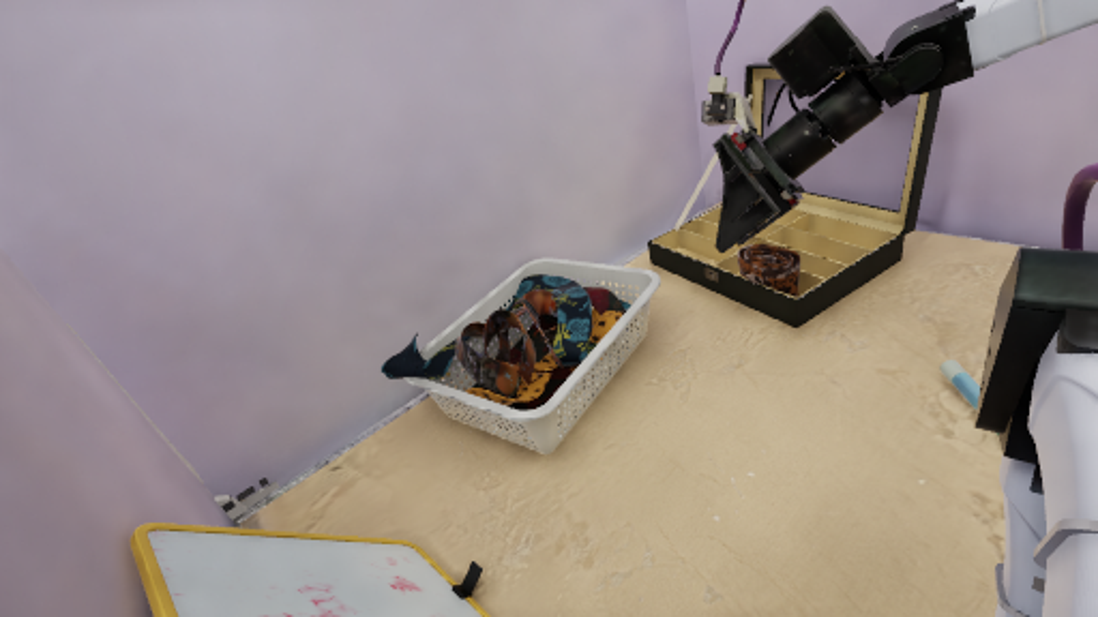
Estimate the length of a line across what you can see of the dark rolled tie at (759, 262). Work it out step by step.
True span: about 10.4 cm
Edge pixels: (738, 255), (799, 275)
Apparent span = sqrt((799 - 738)^2 + (275 - 255)^2) = 64 px
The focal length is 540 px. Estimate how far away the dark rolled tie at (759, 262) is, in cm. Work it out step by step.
Distance from the camera = focal length * true span / apparent span = 540 * 10.4 / 64 = 87.8 cm
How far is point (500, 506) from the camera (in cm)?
65.5
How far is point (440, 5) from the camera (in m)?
0.76
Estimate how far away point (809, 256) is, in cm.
87.7
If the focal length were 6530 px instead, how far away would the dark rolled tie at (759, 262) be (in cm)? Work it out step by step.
Distance from the camera = focal length * true span / apparent span = 6530 * 10.4 / 64 = 1061.1 cm
